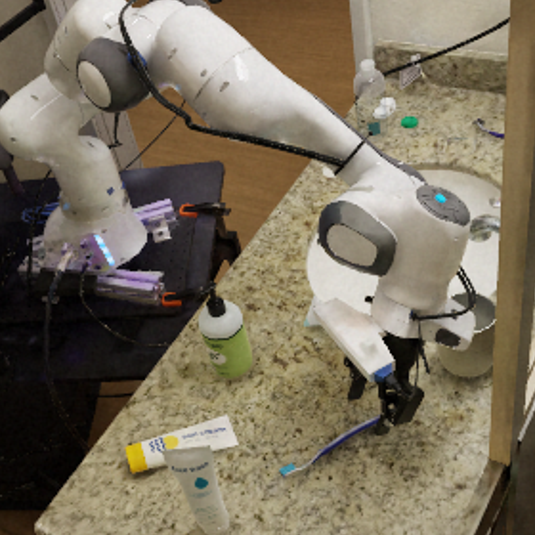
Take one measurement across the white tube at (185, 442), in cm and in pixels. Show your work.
Physical size: about 16.0 cm
Endpoints: (128, 459), (232, 429)
Apparent size = sqrt((232 - 128)^2 + (459 - 429)^2) = 108 px
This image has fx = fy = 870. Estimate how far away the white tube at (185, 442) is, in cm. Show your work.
Distance from the camera = focal length * physical size / apparent size = 870 * 16.0 / 108 = 128.9 cm
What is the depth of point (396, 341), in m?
1.10
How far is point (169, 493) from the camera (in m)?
1.25
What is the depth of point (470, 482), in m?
1.16
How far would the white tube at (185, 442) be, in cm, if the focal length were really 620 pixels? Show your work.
Distance from the camera = focal length * physical size / apparent size = 620 * 16.0 / 108 = 91.9 cm
